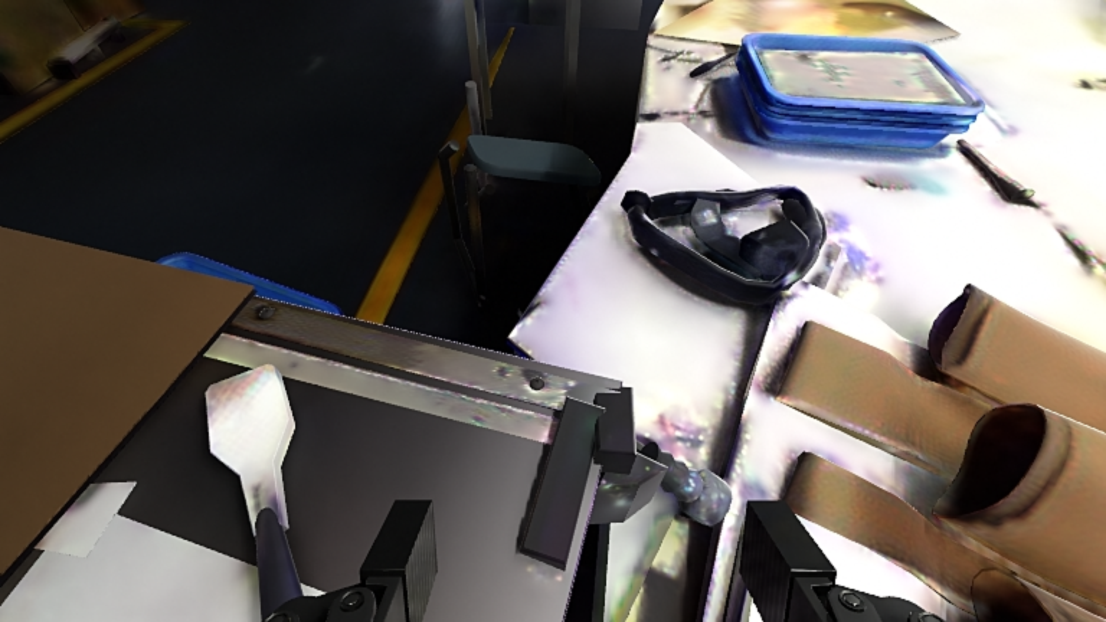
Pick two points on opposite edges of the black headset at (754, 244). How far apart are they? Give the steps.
Physical span: about 16.3 cm
Endpoints: (645, 248), (824, 242)
Apparent span = sqrt((824 - 645)^2 + (248 - 242)^2) = 179 px
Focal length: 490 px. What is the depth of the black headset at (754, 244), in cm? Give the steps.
Depth = focal length * physical span / apparent span = 490 * 16.3 / 179 = 44.6 cm
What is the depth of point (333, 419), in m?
0.267
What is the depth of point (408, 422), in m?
0.267
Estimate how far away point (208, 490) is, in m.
0.241
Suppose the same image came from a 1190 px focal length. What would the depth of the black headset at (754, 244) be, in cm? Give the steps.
Depth = focal length * physical span / apparent span = 1190 * 16.3 / 179 = 108.4 cm
